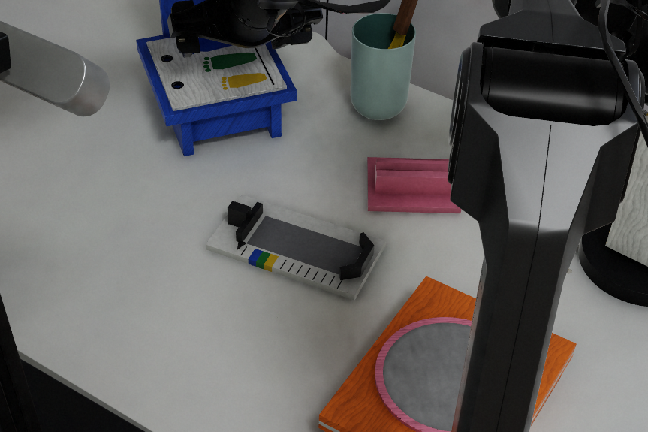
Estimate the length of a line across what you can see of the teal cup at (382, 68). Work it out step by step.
Real span ≈ 12.0 cm
Edges: (381, 120), (384, 12)
Span in pixels = √((384 − 381)² + (120 − 12)²) = 108 px
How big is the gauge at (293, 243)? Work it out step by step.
Real span ≈ 16.9 cm
Edges: (223, 220), (371, 270)
Span in pixels = √((371 − 223)² + (270 − 220)²) = 156 px
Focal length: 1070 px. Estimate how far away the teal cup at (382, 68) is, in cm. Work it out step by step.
Distance = focal length × real span / span in pixels = 1070 × 12.0 / 108 = 118.9 cm
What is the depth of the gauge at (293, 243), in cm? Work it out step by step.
Distance = focal length × real span / span in pixels = 1070 × 16.9 / 156 = 115.9 cm
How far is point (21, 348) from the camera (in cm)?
102.9
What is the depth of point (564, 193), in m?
0.547
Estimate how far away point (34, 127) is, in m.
1.250
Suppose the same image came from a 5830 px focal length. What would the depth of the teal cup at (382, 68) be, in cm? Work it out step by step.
Distance = focal length × real span / span in pixels = 5830 × 12.0 / 108 = 647.8 cm
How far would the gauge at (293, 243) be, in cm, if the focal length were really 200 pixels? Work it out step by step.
Distance = focal length × real span / span in pixels = 200 × 16.9 / 156 = 21.7 cm
